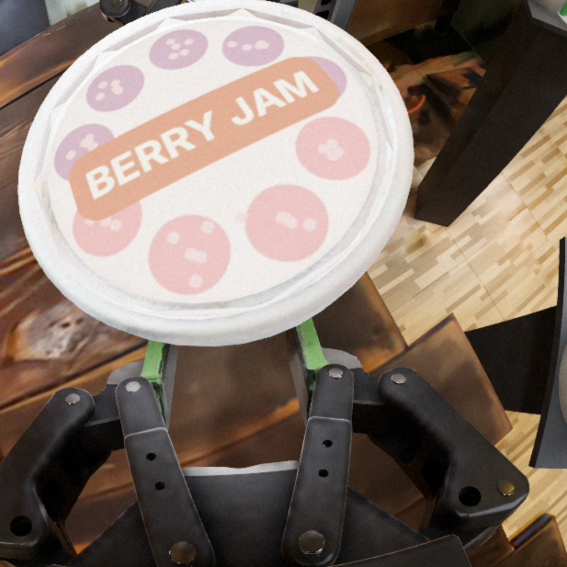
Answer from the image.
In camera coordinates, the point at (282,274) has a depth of 103 mm.
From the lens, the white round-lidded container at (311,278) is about 100 mm away.
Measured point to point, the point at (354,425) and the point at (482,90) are 949 mm apart.
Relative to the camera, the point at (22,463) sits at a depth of 80 mm.
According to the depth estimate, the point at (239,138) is 113 mm from the camera.
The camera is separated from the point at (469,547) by 85 mm.
